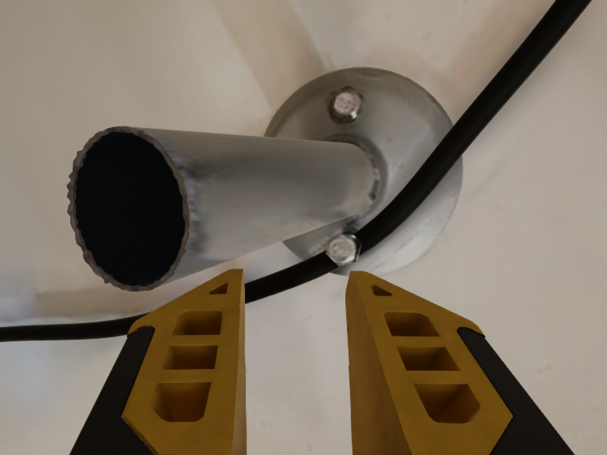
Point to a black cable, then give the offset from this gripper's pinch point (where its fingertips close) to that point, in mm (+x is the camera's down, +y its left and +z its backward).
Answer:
(531, 49), offset (-68, -67, 3)

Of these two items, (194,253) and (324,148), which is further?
(324,148)

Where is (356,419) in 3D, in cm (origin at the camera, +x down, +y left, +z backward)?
(5.0, -1.4, -11.4)

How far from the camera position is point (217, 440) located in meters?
0.071

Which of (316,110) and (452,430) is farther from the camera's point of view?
(316,110)

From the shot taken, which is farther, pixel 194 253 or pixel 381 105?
pixel 381 105

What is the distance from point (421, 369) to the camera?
104mm

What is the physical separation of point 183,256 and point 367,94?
0.354 ft

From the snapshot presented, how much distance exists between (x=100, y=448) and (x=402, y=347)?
63mm

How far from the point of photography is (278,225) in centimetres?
8.6

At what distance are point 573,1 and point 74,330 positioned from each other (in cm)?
22.0

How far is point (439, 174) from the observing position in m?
0.140

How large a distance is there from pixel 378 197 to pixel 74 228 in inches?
4.07

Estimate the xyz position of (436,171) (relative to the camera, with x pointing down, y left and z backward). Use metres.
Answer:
(-0.018, -0.041, -0.139)

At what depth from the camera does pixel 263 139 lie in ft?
0.299

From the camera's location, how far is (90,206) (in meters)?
0.072

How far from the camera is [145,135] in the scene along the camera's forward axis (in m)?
0.059

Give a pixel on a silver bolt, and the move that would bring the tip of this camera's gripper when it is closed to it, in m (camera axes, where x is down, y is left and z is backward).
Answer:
(343,254), offset (-0.008, -0.015, -0.010)

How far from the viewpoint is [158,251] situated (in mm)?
81
